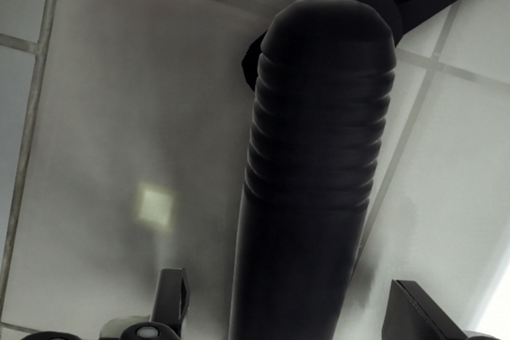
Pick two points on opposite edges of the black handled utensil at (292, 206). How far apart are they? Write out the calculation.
Physical span ~ 2.9 cm
Edges: (241, 199), (366, 217)
Span in pixels = sqrt((366 - 241)**2 + (217 - 199)**2) = 126 px
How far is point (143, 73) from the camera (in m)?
0.152
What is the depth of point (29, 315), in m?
0.177
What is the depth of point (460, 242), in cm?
17.3
